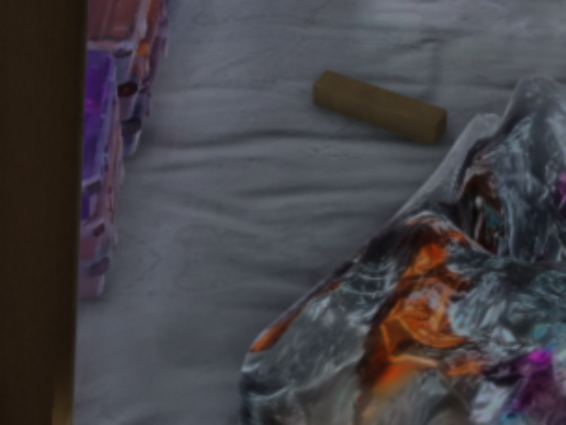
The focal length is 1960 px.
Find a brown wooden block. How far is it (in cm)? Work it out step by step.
Location: (427, 118)
Edge pixels: (313, 84), (446, 130)
Size in the image = √((446 − 313)² + (130 − 84)²) = 141 px
Physical size ≈ 12.2 cm
Depth = focal length × physical size ÷ size in the image = 1960 × 12.2 ÷ 141 = 169.6 cm
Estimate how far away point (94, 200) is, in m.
1.466
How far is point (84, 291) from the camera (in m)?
1.522
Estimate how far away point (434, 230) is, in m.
1.401
